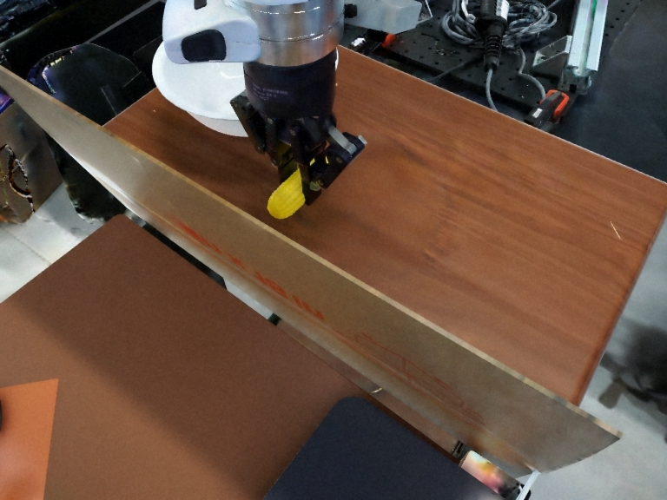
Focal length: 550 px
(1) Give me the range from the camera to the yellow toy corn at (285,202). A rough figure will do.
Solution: 21 in
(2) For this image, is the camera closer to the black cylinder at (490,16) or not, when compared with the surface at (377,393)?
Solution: Yes
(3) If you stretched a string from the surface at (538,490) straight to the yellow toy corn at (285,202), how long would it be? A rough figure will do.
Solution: 37 in
